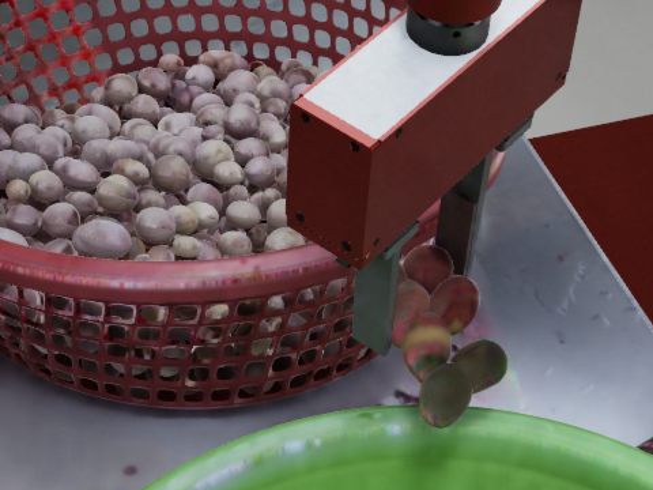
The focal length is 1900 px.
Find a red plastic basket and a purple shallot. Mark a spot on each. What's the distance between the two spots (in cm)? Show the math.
Red plastic basket: at (150, 291), depth ≈ 99.0 cm
Purple shallot: at (105, 244), depth ≈ 105.6 cm
Difference across the image ≈ 4.5 cm
Depth difference = 105.6 − 99.0 = 6.6 cm
Straight-line distance = √(difference across the image² + depth difference²) = √(4.5² + 6.6²) = 8.0 cm
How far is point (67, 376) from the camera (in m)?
1.11
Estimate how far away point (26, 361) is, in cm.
112.3
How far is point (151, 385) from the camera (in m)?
1.08
